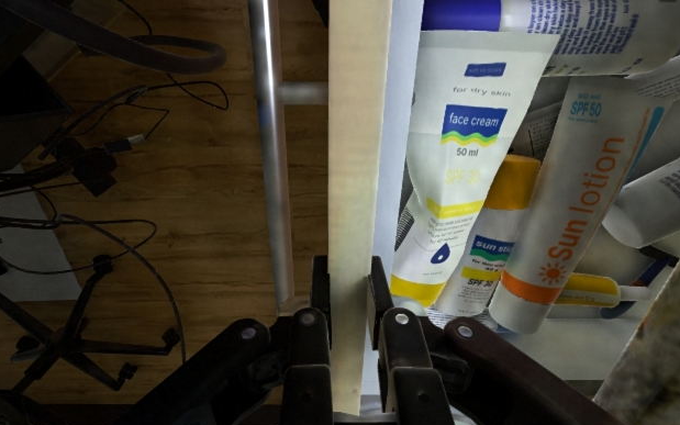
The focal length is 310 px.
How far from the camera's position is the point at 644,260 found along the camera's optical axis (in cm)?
23.2

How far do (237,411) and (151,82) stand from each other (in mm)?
947

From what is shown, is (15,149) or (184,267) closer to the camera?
(15,149)

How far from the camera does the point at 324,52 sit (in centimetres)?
79.8

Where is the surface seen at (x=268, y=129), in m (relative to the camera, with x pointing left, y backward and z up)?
(0.032, -0.139, 0.037)

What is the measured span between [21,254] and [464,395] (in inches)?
56.55

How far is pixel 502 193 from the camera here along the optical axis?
181 mm

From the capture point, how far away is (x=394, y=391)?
72mm

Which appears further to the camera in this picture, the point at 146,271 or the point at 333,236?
the point at 146,271

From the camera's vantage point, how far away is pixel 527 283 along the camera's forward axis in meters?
0.197

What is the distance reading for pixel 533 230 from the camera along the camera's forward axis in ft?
0.626

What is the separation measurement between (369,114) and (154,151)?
96.5 centimetres

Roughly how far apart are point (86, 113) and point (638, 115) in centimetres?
42.3

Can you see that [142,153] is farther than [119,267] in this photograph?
No

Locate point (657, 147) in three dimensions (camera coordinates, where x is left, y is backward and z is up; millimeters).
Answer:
(-195, -198, 39)

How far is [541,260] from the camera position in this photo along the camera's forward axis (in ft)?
0.626

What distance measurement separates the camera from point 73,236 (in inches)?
38.71
